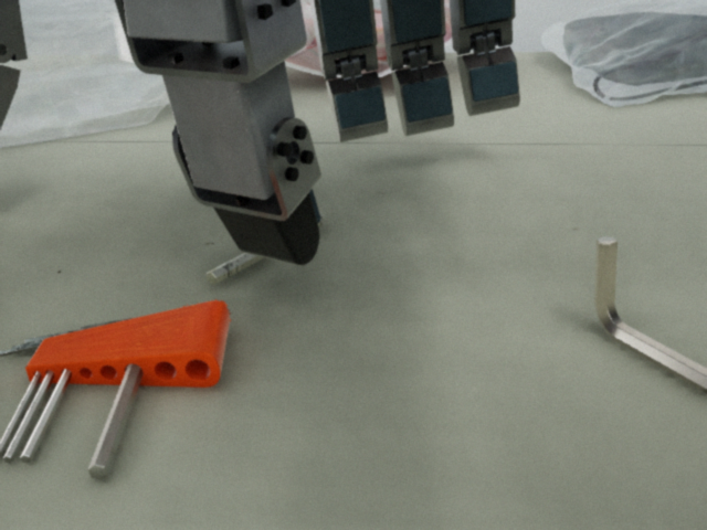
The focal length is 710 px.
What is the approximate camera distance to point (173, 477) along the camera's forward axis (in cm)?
15.2

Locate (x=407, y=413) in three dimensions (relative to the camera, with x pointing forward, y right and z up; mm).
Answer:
(171, 13, -36)

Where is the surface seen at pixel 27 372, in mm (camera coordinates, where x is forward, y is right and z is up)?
(184, -84, -28)

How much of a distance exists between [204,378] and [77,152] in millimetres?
271

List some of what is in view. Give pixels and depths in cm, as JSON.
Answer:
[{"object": "loose hex key", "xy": [620, 334], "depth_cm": 19.6}, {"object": "orange hex key holder", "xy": [157, 337], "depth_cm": 18.8}, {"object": "worn hex key", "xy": [227, 272], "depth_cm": 24.0}, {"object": "smallest hex key", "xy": [9, 434], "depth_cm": 16.3}]

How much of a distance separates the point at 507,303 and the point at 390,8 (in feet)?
0.550

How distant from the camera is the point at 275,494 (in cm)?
14.6

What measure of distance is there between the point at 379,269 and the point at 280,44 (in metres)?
0.096

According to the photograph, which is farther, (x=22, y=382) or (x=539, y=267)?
(x=539, y=267)

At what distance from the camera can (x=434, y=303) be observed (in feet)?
0.735

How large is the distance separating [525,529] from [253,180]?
0.111 metres

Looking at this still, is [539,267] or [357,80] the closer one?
[539,267]

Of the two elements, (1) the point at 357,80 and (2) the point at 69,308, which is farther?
(1) the point at 357,80

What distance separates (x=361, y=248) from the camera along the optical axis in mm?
266

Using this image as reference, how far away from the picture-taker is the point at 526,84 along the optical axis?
581 millimetres

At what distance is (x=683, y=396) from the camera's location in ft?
0.573

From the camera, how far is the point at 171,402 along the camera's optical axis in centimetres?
17.7

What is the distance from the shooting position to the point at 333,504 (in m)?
0.143
